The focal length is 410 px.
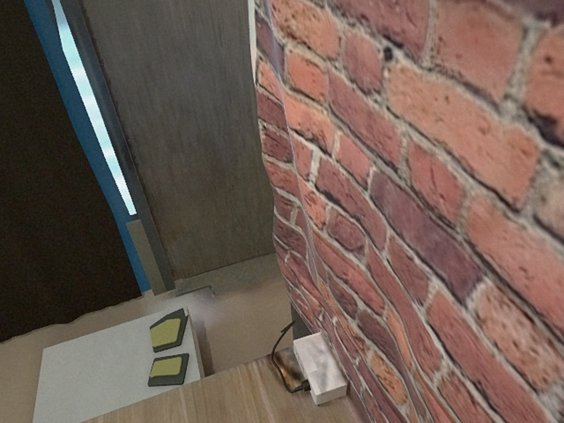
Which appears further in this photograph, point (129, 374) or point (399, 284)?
point (129, 374)

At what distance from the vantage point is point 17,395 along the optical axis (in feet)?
6.15

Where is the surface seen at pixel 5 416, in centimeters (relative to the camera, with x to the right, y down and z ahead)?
(-120.7, 89.5, 180.0)

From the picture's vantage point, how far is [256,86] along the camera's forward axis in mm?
822

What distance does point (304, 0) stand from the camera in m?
0.56

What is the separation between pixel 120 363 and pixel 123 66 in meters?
1.19

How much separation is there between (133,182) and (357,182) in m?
1.49

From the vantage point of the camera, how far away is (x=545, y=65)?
260mm

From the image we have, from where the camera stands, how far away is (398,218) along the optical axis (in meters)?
0.49

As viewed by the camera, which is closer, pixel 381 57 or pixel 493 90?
pixel 493 90

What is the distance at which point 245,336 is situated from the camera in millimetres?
2039

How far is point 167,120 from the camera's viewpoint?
1.78m

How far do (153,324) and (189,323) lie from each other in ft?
0.52

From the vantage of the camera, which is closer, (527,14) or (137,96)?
(527,14)

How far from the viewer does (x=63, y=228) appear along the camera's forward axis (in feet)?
6.09

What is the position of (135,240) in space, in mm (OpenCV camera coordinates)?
(-720, 141, 2023)

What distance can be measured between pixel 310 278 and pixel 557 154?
69.2cm
